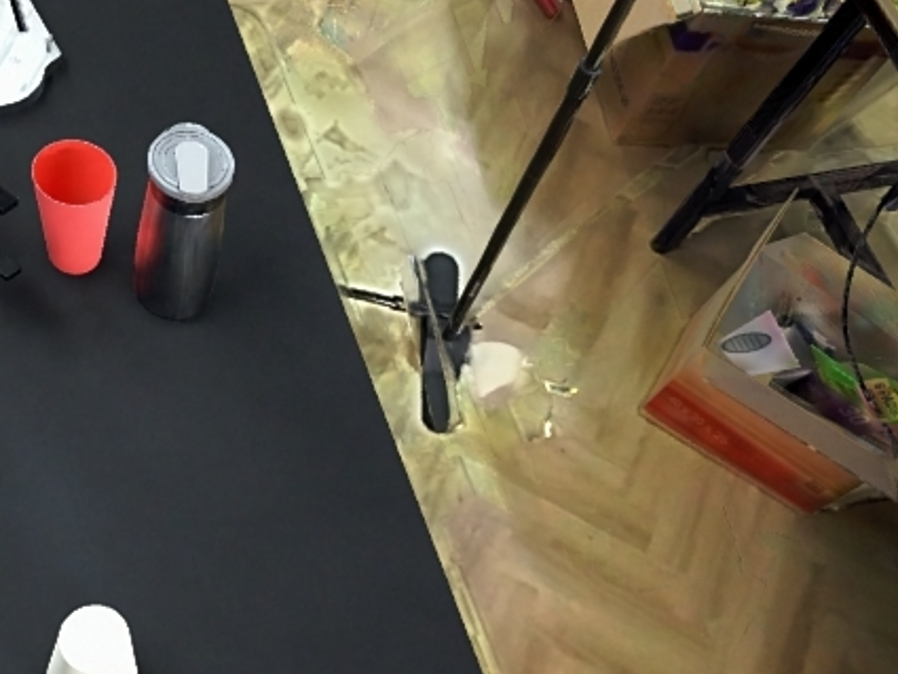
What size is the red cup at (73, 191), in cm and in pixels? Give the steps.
Physical span ~ 15.9 cm
Edge pixels: (73, 139), (73, 274)
Apparent span = 274 - 139 = 135 px
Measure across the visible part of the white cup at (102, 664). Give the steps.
Physical span ~ 7.9 cm
Edge pixels: (48, 664), (135, 664)
Apparent span = 135 - 48 = 87 px
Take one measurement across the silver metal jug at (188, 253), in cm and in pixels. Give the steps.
Physical span ~ 9.1 cm
Edge pixels: (137, 245), (219, 259)
Apparent span = sqrt((219 - 137)**2 + (259 - 245)**2) = 83 px
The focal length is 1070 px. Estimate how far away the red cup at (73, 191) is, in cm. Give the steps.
Distance = focal length * physical span / apparent span = 1070 * 15.9 / 135 = 126.0 cm
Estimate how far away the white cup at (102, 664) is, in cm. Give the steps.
Distance = focal length * physical span / apparent span = 1070 * 7.9 / 87 = 97.2 cm
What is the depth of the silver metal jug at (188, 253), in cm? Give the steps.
Distance = focal length * physical span / apparent span = 1070 * 9.1 / 83 = 117.3 cm
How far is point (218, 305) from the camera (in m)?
1.284
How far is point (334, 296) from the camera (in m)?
1.324
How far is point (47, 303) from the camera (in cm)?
123.7
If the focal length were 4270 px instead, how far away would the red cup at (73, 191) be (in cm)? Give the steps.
Distance = focal length * physical span / apparent span = 4270 * 15.9 / 135 = 502.9 cm
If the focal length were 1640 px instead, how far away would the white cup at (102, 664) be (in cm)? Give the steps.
Distance = focal length * physical span / apparent span = 1640 * 7.9 / 87 = 148.9 cm
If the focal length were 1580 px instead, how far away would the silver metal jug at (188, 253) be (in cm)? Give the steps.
Distance = focal length * physical span / apparent span = 1580 * 9.1 / 83 = 173.2 cm
